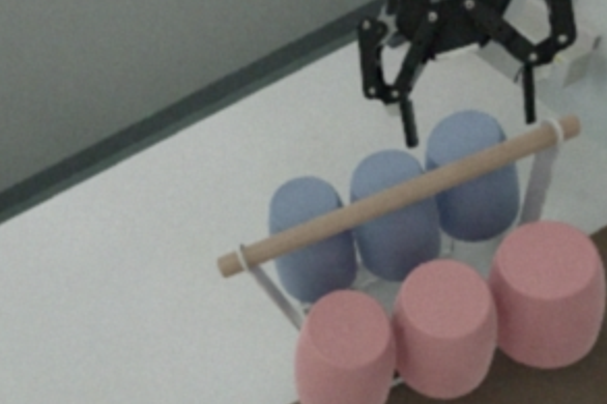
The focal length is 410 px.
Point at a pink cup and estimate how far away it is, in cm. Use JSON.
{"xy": [344, 373], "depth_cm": 23.9}
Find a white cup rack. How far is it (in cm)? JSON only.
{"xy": [552, 143], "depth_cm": 25.9}
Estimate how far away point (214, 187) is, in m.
0.574
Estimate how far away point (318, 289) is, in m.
0.351
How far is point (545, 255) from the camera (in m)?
0.240
